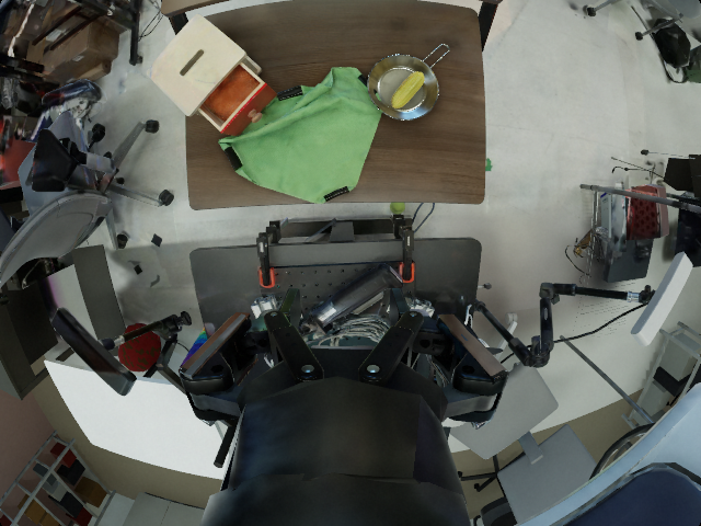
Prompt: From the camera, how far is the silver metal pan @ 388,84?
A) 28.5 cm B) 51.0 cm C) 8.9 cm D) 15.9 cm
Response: B

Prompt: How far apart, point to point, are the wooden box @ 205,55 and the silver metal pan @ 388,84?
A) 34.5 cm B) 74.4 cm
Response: A

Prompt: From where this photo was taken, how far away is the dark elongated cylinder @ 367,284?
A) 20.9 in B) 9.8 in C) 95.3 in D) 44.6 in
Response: A

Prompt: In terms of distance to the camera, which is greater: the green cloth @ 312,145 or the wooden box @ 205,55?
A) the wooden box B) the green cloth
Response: B

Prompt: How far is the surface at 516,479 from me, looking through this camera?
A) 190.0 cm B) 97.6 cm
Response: B

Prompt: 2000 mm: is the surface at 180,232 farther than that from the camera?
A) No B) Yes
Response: A

